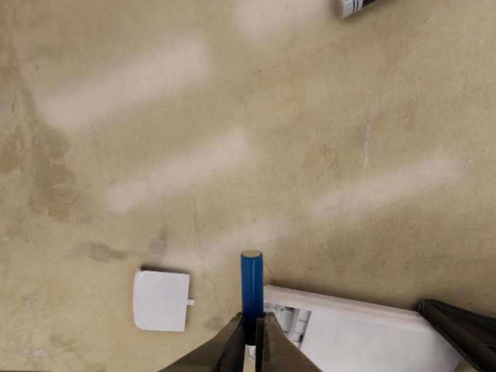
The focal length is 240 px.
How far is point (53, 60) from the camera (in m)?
0.122
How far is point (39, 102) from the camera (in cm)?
12.8
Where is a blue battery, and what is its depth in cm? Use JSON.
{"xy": [251, 298], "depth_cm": 10.5}
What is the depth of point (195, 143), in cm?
13.2
